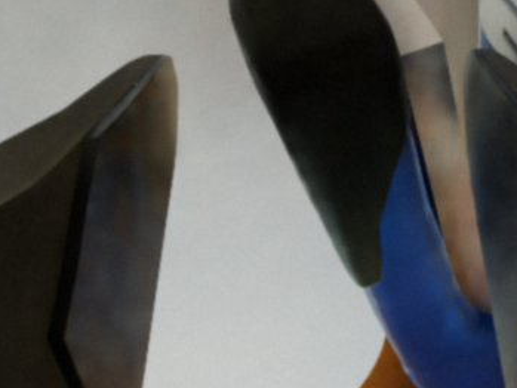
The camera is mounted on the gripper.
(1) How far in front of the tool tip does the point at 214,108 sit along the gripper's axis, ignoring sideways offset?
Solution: Something like 0.081 metres.
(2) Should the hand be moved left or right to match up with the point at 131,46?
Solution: From what I can see, left.
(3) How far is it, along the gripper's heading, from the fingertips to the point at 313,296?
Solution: Around 0.051 metres forward.
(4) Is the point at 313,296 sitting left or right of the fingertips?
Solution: Left for the point at 313,296.
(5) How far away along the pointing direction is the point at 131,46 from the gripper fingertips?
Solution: That'd be 0.085 metres.
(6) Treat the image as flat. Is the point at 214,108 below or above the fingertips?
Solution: The point at 214,108 appears below the fingertips in the image.
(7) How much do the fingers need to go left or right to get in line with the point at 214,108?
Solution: Estimate: 0.048 metres left.
